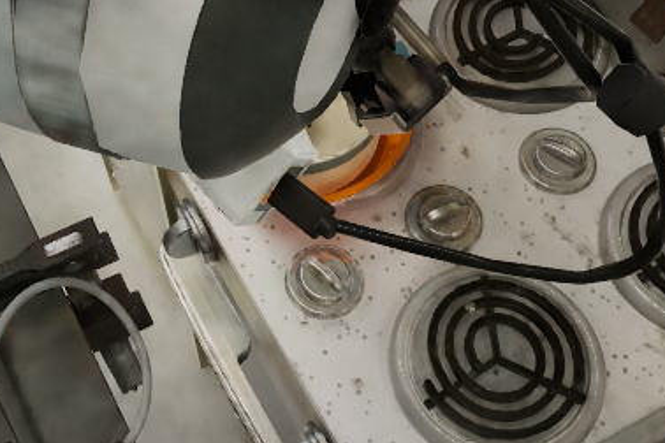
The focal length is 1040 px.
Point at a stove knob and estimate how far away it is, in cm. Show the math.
Location: (322, 276)
Endpoints: (297, 277), (351, 277)
Size in pixels = 351 − 297 = 54 px
Real size ≈ 3.6 cm
Depth = focal length × real size / size in pixels = 1040 × 3.6 / 54 = 69.3 cm
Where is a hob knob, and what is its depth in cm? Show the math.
Location: (435, 213)
Endpoints: (425, 198), (464, 237)
Size in pixels = √((464 − 425)² + (237 − 198)²) = 55 px
Real size ≈ 3.7 cm
Depth = focal length × real size / size in pixels = 1040 × 3.7 / 55 = 70.0 cm
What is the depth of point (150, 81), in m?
0.251
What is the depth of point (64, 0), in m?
0.252
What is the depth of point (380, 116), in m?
0.476
